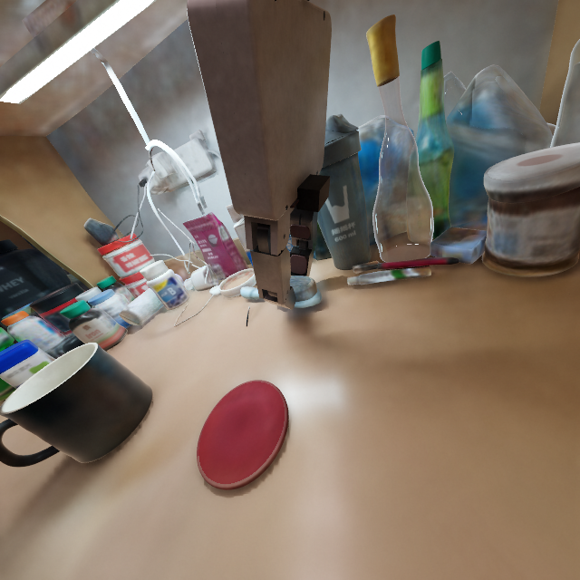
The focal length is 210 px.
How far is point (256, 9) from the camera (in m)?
0.106
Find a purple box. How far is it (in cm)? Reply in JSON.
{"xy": [226, 264], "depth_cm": 54.6}
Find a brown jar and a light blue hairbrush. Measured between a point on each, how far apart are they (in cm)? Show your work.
Brown jar: at (515, 246), depth: about 23.1 cm
Light blue hairbrush: at (306, 284), depth: about 32.3 cm
Gap in the image plane: about 22.0 cm
Depth gap = 32.3 - 23.1 = 9.2 cm
Straight-line distance = sqrt(gap in the image plane^2 + depth gap^2) = sqrt(22.0^2 + 9.2^2) = 23.8 cm
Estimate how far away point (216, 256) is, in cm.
55.1
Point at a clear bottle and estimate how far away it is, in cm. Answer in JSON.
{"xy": [393, 238], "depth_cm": 32.3}
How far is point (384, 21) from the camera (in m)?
0.224
